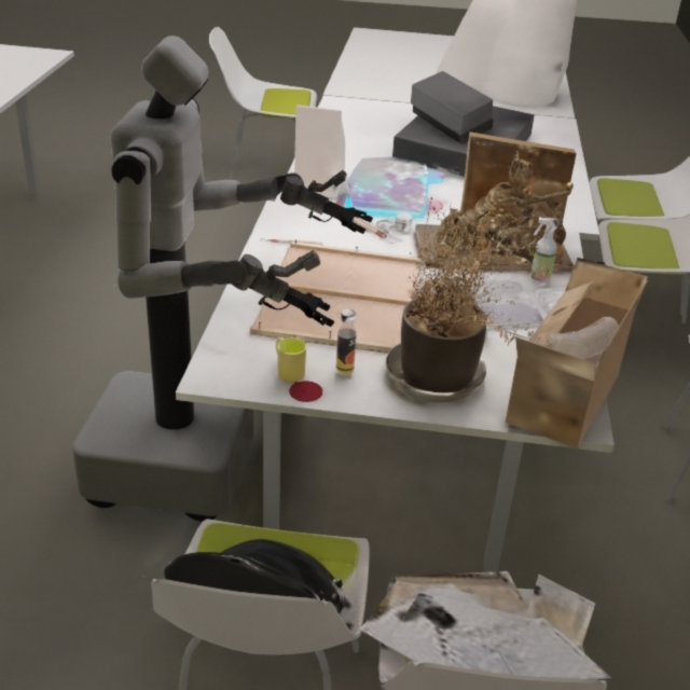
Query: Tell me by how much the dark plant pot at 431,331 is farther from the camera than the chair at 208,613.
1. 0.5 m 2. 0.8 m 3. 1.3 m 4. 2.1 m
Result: 1
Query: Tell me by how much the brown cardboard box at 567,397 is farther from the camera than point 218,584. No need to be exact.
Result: 0.3 m
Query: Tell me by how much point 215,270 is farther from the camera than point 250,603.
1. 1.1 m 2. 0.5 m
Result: 2
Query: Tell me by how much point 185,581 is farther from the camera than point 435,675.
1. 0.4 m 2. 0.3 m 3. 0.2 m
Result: 2
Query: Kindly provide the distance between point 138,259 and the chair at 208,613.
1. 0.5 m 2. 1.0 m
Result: 2
